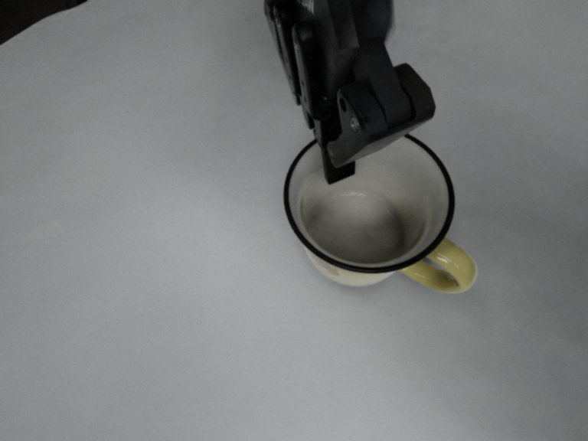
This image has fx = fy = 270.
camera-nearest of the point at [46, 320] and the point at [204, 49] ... The point at [46, 320].
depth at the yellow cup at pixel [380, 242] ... 22.0 centimetres.
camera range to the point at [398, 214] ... 22.3 centimetres.
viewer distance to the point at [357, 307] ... 21.7 centimetres.
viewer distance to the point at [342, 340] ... 20.9 centimetres.
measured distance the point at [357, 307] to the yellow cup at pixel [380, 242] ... 5.6 centimetres.
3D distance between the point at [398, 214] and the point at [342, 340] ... 11.0 centimetres.
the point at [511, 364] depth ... 19.0 centimetres.
